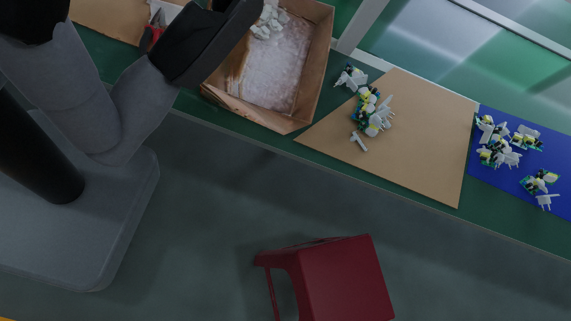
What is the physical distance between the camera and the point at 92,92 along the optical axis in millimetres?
436

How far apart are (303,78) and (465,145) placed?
1.666ft

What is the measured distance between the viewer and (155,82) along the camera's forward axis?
526 mm

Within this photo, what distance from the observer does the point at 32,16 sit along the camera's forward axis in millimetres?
308

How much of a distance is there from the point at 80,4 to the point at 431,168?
957 millimetres

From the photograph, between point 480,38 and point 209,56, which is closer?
point 209,56

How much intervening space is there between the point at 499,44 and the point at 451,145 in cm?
51.3

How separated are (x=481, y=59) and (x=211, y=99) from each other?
914 millimetres

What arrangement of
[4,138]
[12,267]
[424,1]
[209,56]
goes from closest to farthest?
[209,56] < [4,138] < [12,267] < [424,1]

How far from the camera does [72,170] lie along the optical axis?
39.85 inches

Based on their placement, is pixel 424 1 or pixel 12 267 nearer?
pixel 12 267

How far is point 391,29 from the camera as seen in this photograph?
1069mm

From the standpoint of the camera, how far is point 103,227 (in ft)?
3.675

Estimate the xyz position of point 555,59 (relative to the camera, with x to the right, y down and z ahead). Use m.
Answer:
(0.992, -0.370, 1.256)

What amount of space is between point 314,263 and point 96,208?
2.418 feet

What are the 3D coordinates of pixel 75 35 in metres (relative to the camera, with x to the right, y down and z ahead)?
(-0.236, -0.141, 0.384)

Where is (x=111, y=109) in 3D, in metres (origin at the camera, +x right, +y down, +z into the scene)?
(-0.254, -0.074, 0.499)

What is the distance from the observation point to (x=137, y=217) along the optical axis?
49.44 inches

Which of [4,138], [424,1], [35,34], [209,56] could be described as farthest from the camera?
[424,1]

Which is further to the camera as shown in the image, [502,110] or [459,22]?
[459,22]

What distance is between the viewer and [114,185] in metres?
1.171

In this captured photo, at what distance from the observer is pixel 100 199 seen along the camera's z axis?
114.4 centimetres

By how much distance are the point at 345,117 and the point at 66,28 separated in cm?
66.0
